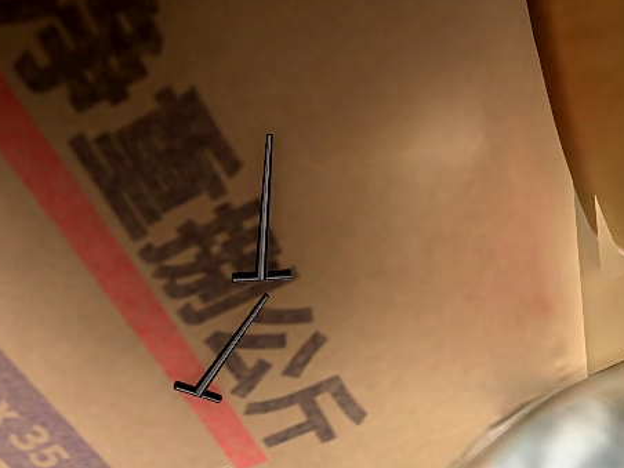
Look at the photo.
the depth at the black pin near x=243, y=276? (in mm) Approximately 212 millimetres
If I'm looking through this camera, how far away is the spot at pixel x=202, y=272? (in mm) Approximately 209 millimetres
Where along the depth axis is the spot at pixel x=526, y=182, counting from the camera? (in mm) Approximately 244 millimetres
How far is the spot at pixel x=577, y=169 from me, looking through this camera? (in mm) Approximately 241 millimetres
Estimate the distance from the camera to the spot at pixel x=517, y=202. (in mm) Approximately 248 millimetres
